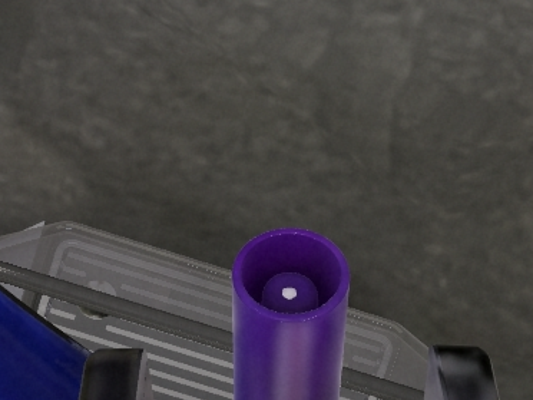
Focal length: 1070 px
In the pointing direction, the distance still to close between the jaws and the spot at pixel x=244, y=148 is 9.1 cm.
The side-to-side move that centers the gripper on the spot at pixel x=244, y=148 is 0.8 cm to the left.
